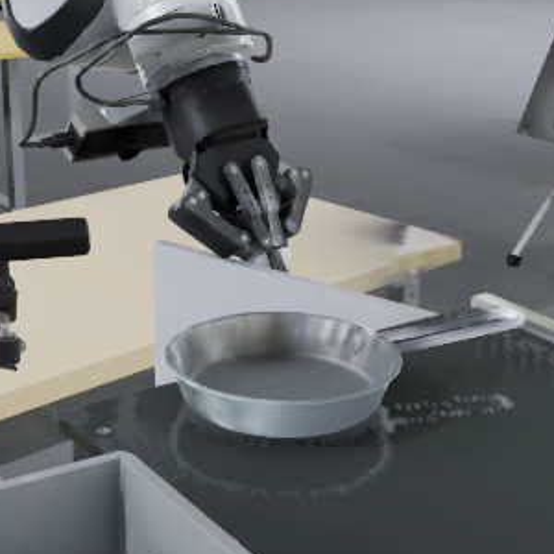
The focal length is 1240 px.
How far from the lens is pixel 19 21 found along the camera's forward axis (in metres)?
0.953

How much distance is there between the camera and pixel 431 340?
680 mm

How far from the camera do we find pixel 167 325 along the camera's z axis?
963 millimetres

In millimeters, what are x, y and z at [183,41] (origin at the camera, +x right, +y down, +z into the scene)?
(-64, -159, 852)

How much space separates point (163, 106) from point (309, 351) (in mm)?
280

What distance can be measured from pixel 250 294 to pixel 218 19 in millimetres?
195

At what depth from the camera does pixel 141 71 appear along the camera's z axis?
90.8cm

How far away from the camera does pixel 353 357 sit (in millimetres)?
693

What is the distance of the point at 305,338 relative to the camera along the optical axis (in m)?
0.708

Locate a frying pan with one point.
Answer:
(240, 359)

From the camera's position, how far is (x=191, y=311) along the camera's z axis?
0.943m

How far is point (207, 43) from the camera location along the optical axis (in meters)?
0.874

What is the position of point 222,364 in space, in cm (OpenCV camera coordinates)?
(-3.1, 4.9, 69.5)

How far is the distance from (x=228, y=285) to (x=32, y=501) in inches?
18.31
